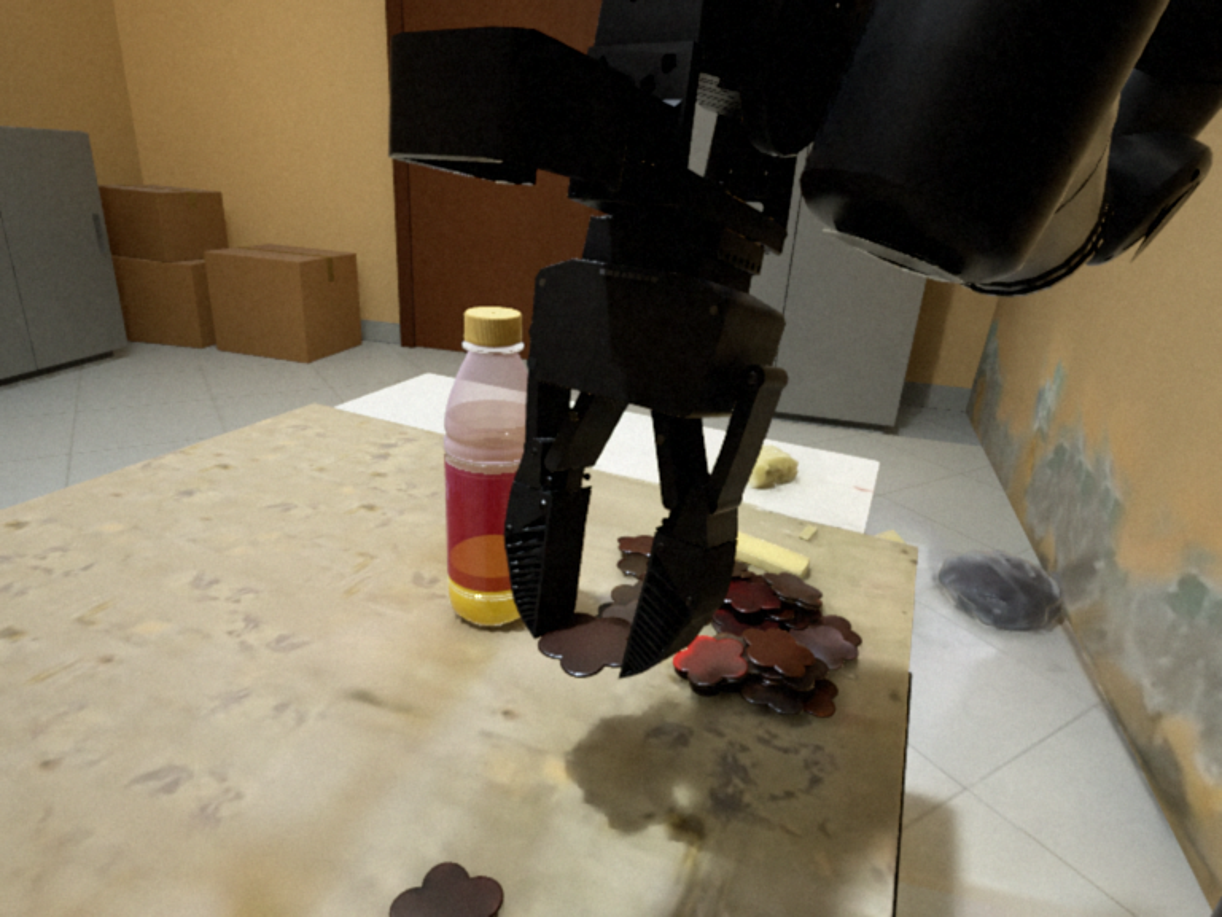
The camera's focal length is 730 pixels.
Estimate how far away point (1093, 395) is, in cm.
170.0
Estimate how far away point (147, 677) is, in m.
0.375
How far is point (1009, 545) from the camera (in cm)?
190.5
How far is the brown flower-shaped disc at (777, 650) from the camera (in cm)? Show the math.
True span ≈ 4.0 cm
Endpoints: (743, 637), (814, 665)
Span in pixels = √((814 − 743)² + (665 − 637)²) = 76 px
Depth = focal length × true span / span in pixels = 730 × 4.0 / 76 = 38.4 cm
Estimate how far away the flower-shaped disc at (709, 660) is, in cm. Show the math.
True span ≈ 3.9 cm
Endpoints: (673, 660), (744, 660)
Span in pixels = 744 − 673 = 71 px
Depth = focal length × true span / span in pixels = 730 × 3.9 / 71 = 40.1 cm
